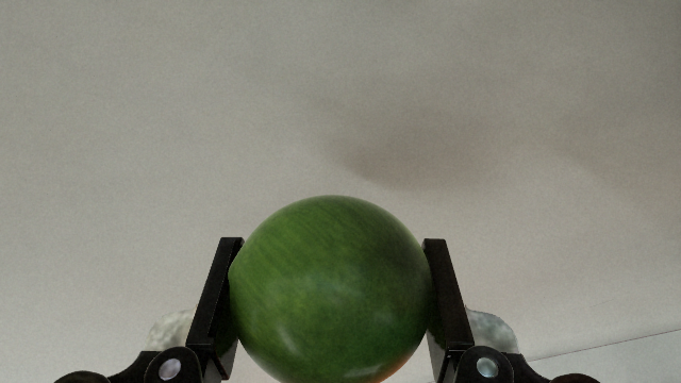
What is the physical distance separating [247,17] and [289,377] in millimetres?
99

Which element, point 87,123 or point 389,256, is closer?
point 389,256

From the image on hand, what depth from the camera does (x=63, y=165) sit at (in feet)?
0.538

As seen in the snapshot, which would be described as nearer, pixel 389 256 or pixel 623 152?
pixel 389 256

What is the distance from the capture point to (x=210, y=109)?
13.8 centimetres

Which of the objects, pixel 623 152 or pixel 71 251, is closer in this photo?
pixel 623 152

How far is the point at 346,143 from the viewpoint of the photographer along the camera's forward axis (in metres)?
0.152

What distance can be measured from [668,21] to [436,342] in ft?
0.373

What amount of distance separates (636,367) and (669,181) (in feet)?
0.920

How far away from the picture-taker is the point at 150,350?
0.319ft

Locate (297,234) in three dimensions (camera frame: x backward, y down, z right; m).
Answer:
(-0.099, 0.011, -0.011)

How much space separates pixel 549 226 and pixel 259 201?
150 millimetres

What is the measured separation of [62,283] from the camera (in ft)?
0.871

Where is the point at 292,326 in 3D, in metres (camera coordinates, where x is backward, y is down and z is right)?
(-0.092, 0.032, -0.012)

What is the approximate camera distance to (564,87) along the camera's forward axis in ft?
0.427

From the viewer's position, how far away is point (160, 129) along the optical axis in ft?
0.481

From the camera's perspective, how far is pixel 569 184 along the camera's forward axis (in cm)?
17.3
